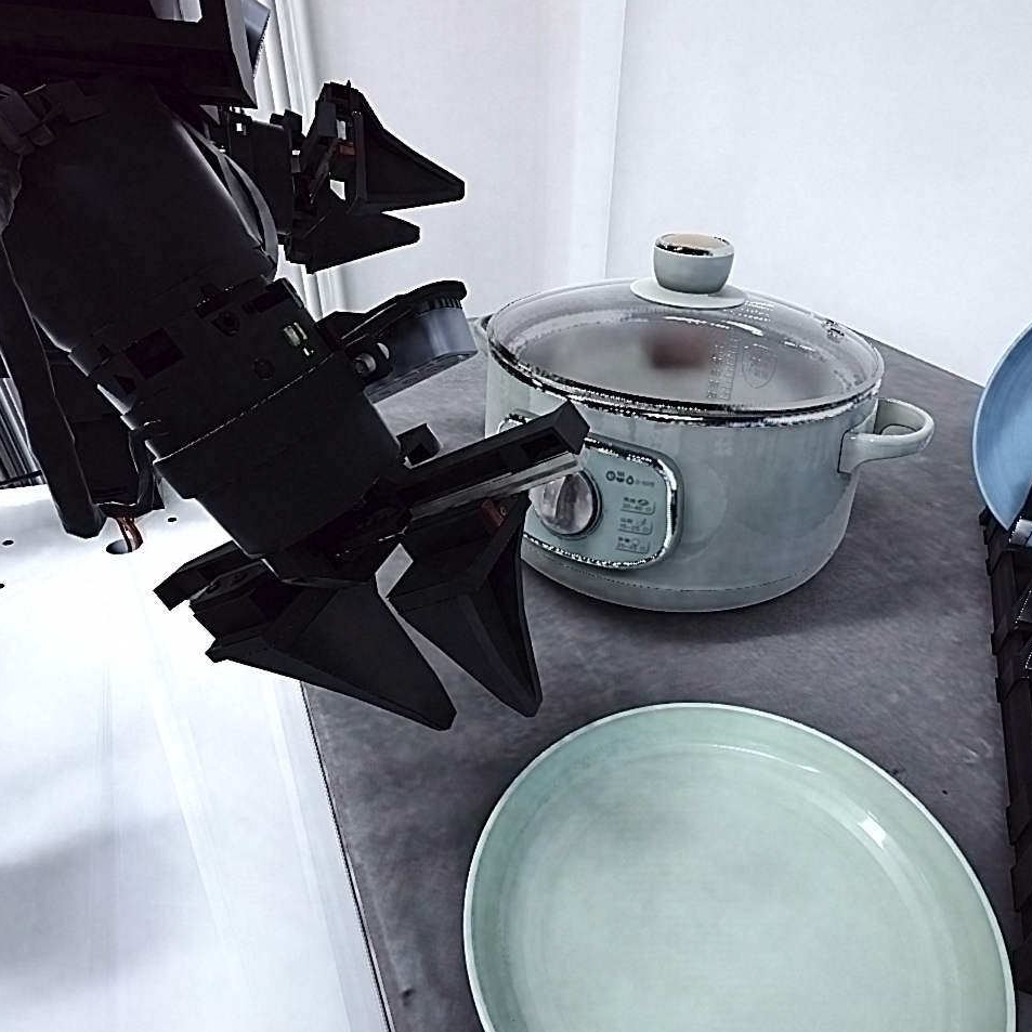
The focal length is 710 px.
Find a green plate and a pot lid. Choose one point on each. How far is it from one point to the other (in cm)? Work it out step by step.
Green plate: at (706, 992), depth: about 25.9 cm
Pot lid: at (567, 337), depth: about 38.1 cm
Gap in the image plane: about 29.0 cm
Depth gap = 38.1 - 25.9 = 12.2 cm
Straight-line distance = sqrt(gap in the image plane^2 + depth gap^2) = sqrt(29.0^2 + 12.2^2) = 31.5 cm
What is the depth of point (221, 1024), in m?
0.240
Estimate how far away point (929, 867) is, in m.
0.293
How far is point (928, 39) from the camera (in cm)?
78.7
